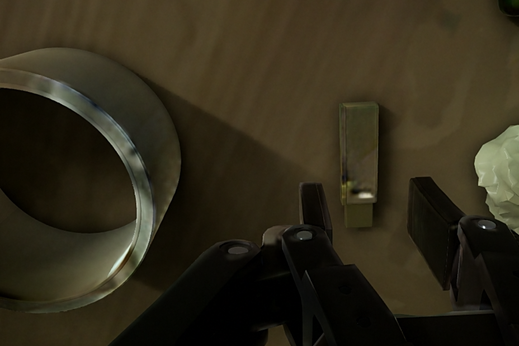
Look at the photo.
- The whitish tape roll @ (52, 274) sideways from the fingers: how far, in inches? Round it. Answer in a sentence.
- Relative to the jaws, the side-to-side position of the whitish tape roll @ (52, 274) is 5 in left.
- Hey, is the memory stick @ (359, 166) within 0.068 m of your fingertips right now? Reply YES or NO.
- YES.
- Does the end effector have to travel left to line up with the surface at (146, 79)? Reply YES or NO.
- YES.
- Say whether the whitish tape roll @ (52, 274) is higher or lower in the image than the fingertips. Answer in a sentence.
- In the image, the whitish tape roll @ (52, 274) appears lower than the fingertips.
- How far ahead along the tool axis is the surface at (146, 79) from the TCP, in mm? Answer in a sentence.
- Measured along the approach axis, the fingertips are short of the surface at (146, 79) by 43 mm.
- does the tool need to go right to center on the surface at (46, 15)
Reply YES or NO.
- NO.
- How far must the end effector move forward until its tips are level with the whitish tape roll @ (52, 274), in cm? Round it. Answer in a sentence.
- Looking down the gripper's axis, the fingertips are behind the whitish tape roll @ (52, 274) by 1 cm.
